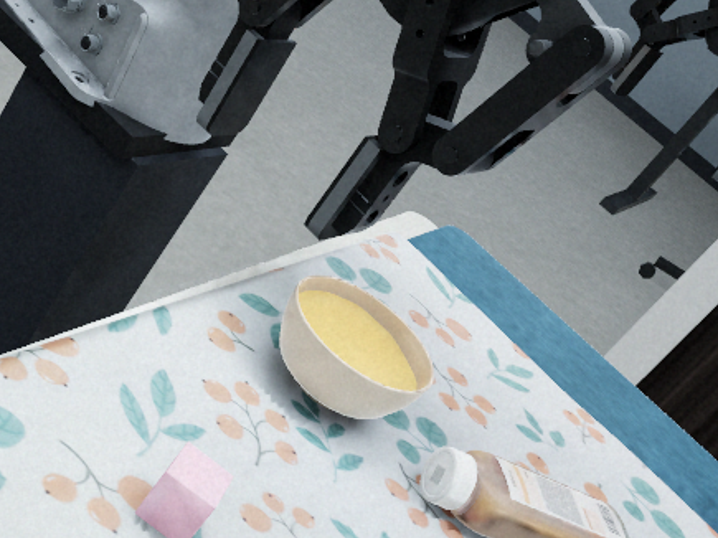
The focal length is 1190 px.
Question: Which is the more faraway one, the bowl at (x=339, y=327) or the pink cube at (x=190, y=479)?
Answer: bowl

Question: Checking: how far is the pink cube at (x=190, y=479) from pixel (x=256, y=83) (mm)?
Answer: 298

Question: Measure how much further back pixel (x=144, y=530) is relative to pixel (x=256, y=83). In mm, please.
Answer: 236

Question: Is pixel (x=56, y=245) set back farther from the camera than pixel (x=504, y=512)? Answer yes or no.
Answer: Yes

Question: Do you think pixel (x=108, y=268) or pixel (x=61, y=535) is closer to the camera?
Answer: pixel (x=61, y=535)

